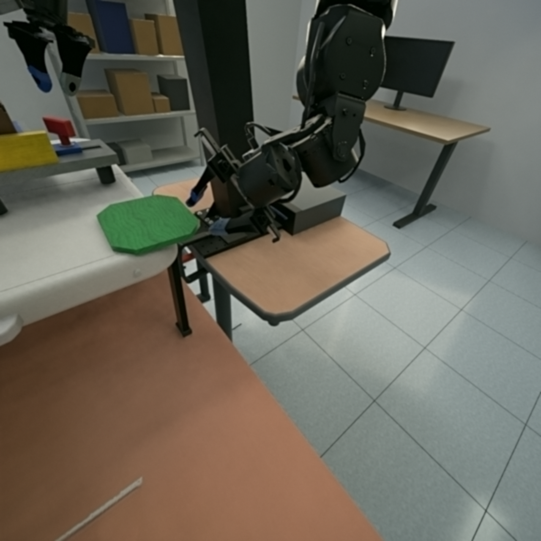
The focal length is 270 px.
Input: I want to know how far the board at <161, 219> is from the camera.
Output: 39.1 centimetres
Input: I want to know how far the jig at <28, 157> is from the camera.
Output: 36.6 centimetres
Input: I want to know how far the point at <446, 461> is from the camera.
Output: 102.5 centimetres
